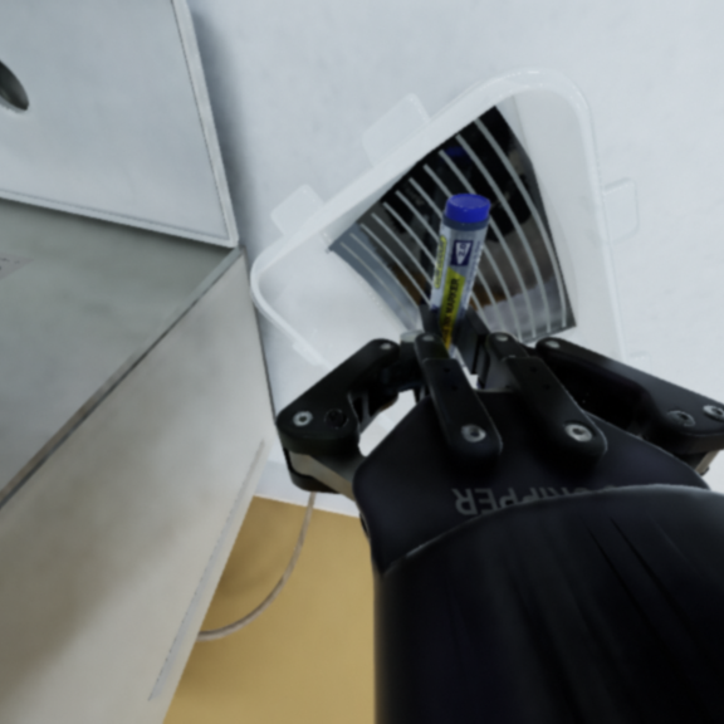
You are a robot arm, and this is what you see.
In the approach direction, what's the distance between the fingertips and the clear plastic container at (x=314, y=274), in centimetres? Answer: 0.7 cm.
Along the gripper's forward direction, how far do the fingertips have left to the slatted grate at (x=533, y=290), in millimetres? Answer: 22 mm.
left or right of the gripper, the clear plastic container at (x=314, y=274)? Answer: Left.
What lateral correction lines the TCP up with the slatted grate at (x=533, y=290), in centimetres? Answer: Right 5.9 cm.
